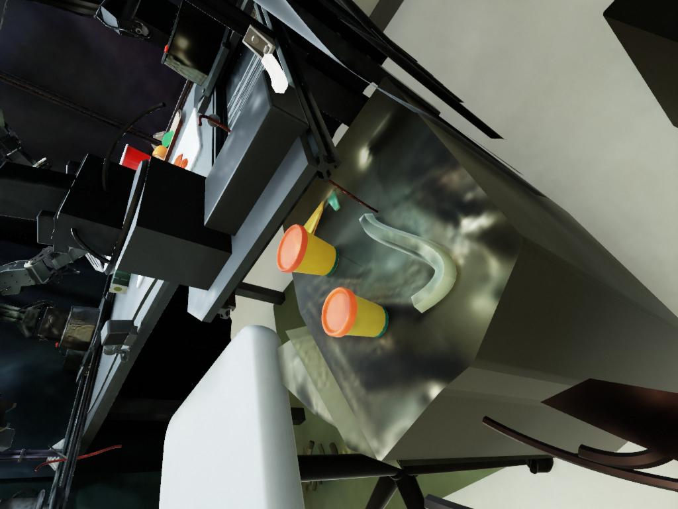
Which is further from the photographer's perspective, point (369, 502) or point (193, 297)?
point (369, 502)

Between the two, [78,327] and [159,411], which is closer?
[78,327]

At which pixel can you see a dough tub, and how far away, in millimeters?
[367,319], 384 millimeters

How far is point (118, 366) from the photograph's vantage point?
0.789 metres

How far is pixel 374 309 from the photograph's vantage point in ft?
1.298

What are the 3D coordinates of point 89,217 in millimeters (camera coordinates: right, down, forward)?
(-193, -28, 287)

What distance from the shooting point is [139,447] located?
45.65 inches

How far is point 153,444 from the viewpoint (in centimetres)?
118.4

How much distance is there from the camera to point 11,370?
3.788 feet

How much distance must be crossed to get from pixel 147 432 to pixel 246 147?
125.8 centimetres

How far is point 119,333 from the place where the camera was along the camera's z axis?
0.699 metres

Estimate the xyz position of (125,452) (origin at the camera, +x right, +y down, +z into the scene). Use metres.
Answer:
(-0.652, 0.605, 1.134)

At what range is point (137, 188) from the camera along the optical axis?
0.304 meters

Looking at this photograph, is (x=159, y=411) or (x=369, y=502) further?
(x=159, y=411)

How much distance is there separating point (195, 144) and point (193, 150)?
1.4cm

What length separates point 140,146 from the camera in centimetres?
124.1

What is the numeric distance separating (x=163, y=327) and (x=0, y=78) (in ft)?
3.050

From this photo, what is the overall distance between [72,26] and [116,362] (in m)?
0.881
